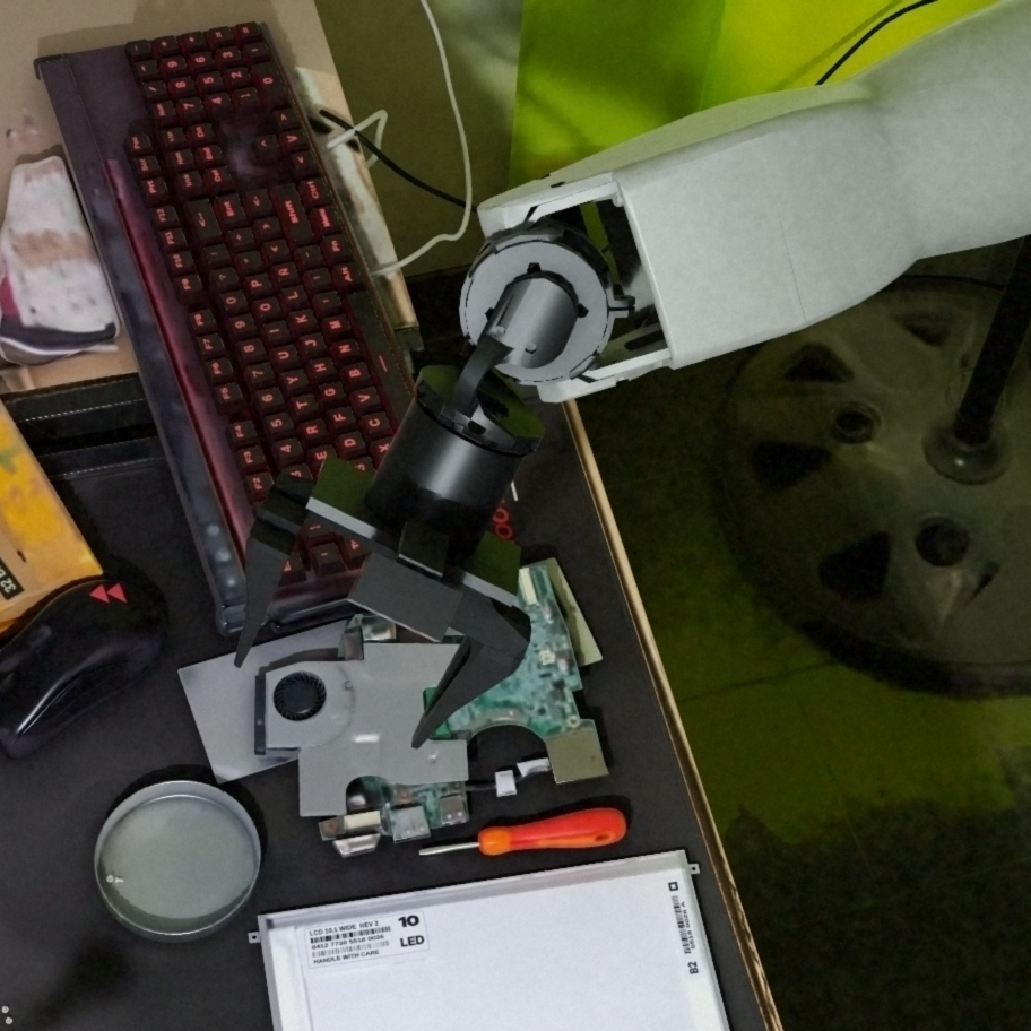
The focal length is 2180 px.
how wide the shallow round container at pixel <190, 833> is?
8.9 centimetres.

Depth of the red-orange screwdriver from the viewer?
119.3 centimetres.

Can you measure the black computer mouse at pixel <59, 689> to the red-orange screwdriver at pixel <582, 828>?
29.8 centimetres.

